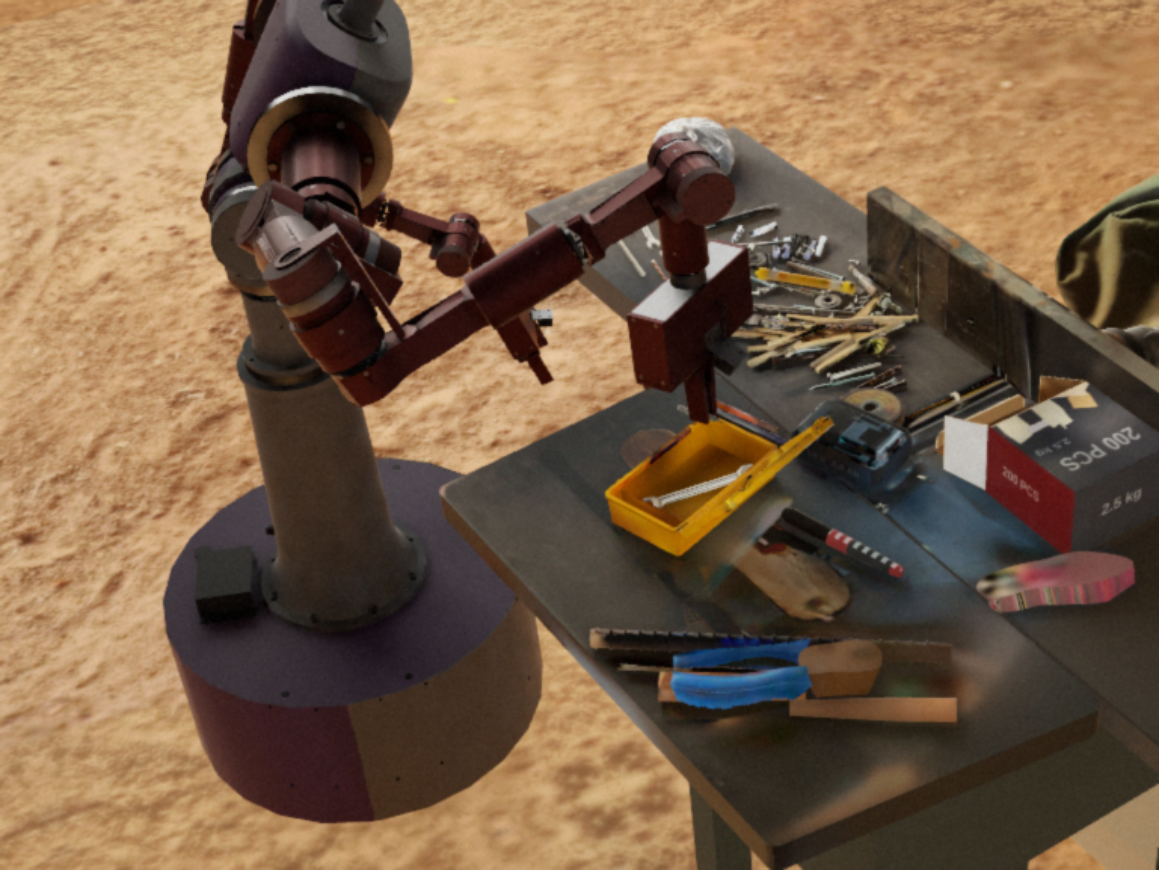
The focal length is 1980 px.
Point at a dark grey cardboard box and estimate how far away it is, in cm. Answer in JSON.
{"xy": [1084, 447], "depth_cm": 204.3}
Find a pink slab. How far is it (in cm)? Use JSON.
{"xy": [1019, 589], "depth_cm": 200.0}
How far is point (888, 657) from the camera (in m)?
1.95
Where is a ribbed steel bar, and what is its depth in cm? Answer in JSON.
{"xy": [619, 636], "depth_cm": 199.5}
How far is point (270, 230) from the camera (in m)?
2.06
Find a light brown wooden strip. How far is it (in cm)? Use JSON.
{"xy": [921, 709], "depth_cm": 188.3}
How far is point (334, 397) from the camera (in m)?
2.75
